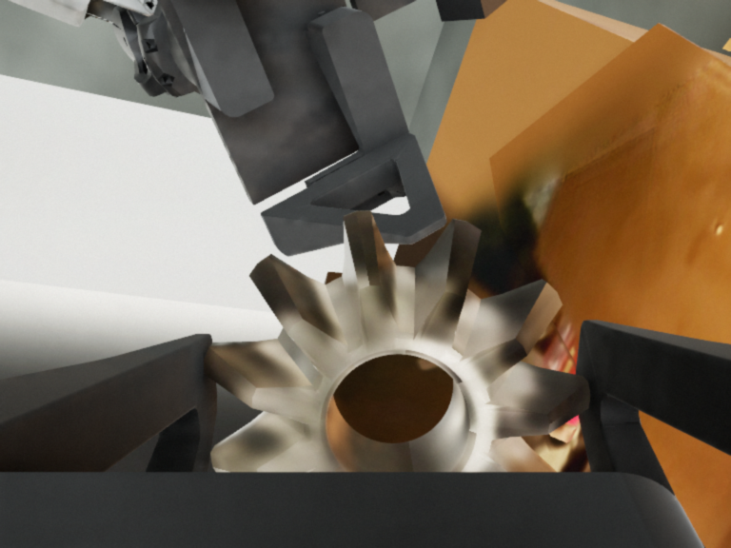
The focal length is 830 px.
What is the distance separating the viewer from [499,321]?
12.3 centimetres

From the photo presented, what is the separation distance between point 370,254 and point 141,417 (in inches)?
1.54

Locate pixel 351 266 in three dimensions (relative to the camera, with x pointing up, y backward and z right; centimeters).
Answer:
(0.1, -12.0, -0.2)

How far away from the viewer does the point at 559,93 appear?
88.3 cm

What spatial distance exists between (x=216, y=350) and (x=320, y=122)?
0.218m

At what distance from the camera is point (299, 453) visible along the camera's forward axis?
0.386 ft

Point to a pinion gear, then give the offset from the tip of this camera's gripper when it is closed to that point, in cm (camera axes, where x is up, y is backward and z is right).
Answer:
(493, 384), offset (-0.1, 1.7, 1.4)

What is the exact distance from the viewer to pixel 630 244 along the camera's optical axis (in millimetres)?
726

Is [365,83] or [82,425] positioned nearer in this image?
[82,425]

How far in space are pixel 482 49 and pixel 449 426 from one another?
98.6 centimetres

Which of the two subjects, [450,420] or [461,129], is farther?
[461,129]

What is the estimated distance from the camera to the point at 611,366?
117 mm

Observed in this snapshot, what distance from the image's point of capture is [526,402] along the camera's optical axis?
11.9cm

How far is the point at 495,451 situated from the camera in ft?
0.399

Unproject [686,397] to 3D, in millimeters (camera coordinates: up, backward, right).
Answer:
(-14, -93, 36)

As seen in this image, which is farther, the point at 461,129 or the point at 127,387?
the point at 461,129

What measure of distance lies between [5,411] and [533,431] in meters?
0.072

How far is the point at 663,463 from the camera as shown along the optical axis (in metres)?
0.657
